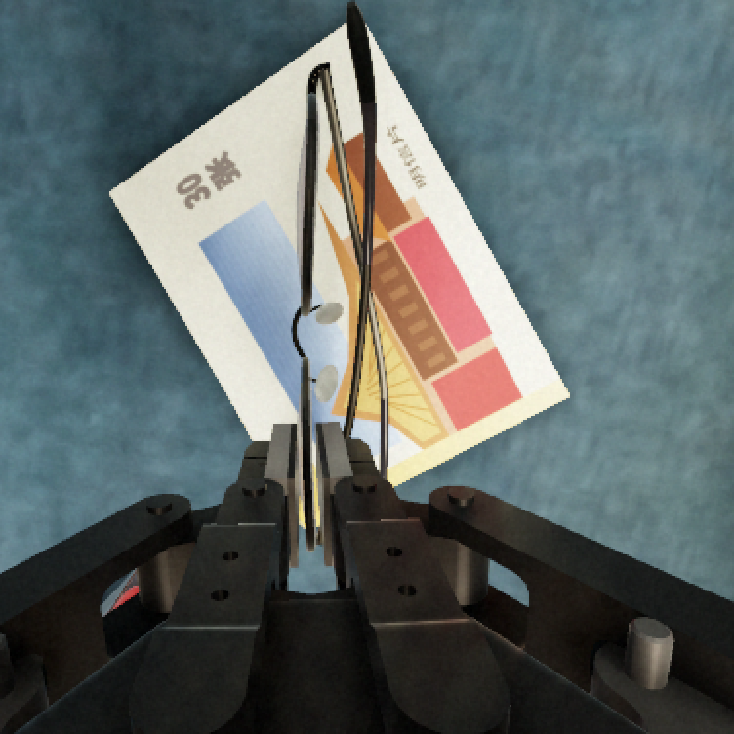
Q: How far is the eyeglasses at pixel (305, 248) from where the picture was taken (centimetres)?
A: 12.4 centimetres
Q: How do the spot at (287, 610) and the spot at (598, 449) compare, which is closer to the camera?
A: the spot at (287, 610)
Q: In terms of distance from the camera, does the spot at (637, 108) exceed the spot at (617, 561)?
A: yes
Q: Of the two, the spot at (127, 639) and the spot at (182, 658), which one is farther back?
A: the spot at (127, 639)
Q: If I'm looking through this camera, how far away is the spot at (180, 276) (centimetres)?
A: 18.8 centimetres
